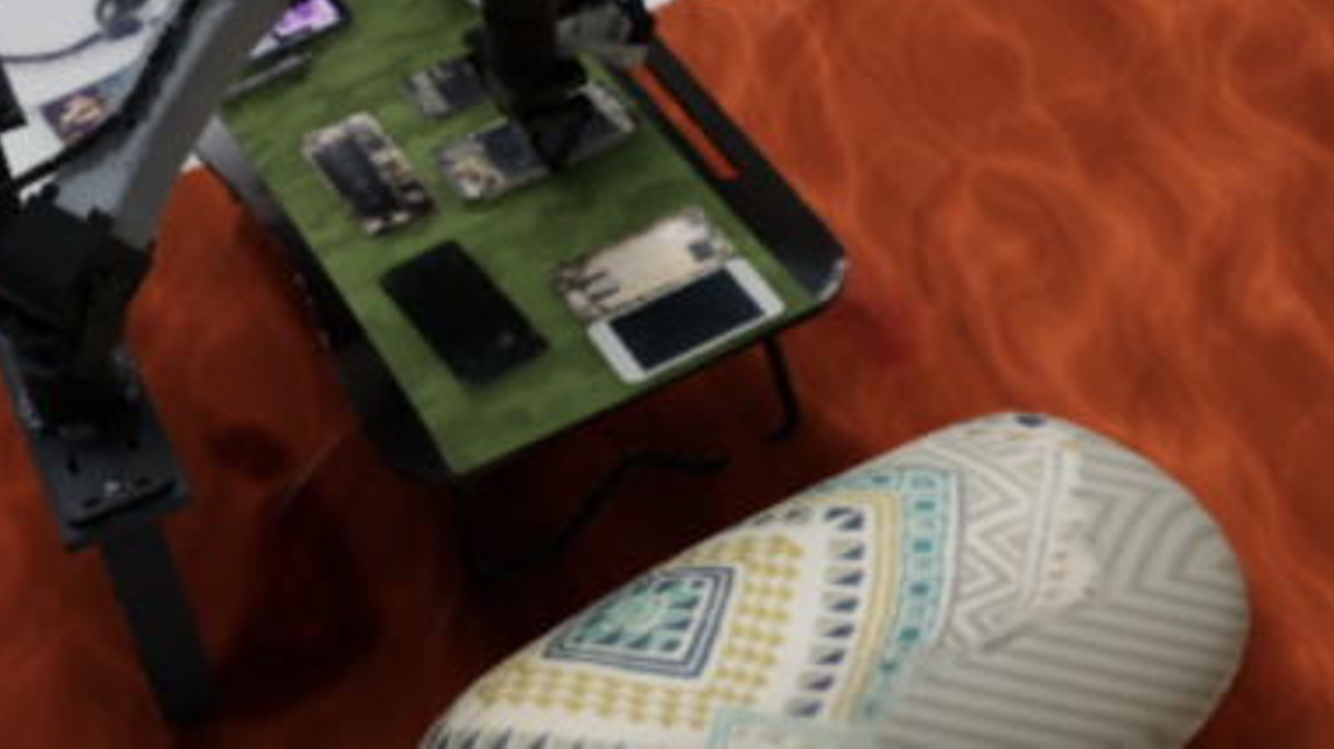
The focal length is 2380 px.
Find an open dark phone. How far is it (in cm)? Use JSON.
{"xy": [474, 180], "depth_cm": 192.9}
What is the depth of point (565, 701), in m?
1.632
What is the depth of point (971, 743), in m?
1.608
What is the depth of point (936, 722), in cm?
161.0
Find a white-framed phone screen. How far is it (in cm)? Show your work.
Location: (624, 334)
Opposite edges: (605, 358), (762, 283)
Apparent size = sqrt((762 - 605)**2 + (358 - 283)**2) = 174 px
True size ~ 13.8 cm
Distance from the camera = focal length * true size / apparent size = 2380 * 13.8 / 174 = 188.8 cm
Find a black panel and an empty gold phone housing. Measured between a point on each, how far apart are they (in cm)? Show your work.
Black panel: at (460, 337), depth ~ 180.7 cm
Empty gold phone housing: at (674, 257), depth ~ 186.4 cm
Offset across the image ~ 17.0 cm
Depth offset = 186.4 - 180.7 = 5.7 cm
Straight-line distance = sqrt(offset across the image**2 + depth offset**2) = sqrt(17.0**2 + 5.7**2) = 17.9 cm
